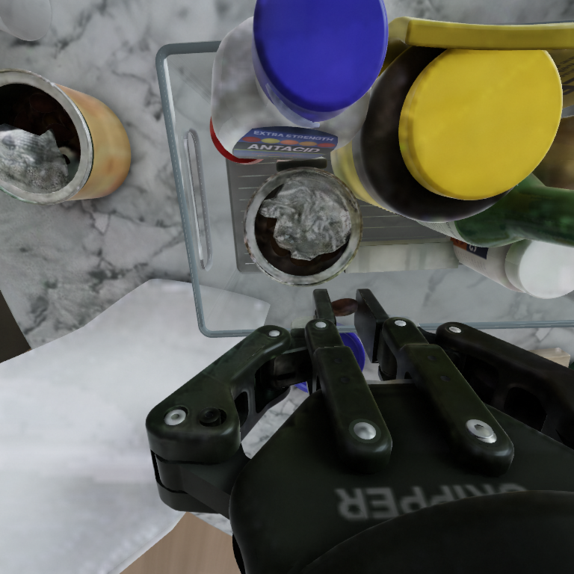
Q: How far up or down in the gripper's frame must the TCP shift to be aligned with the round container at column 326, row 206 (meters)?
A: 0.039 up
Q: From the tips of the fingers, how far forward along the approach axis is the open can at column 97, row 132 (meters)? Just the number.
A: 0.109
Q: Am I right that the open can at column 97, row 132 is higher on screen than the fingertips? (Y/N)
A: Y
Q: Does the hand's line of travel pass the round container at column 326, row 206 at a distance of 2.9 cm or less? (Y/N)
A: N
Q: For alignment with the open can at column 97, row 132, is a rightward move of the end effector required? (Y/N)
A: N
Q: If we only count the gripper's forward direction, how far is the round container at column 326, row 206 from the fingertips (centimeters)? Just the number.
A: 8.4
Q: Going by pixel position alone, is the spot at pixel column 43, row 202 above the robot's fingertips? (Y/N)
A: Y
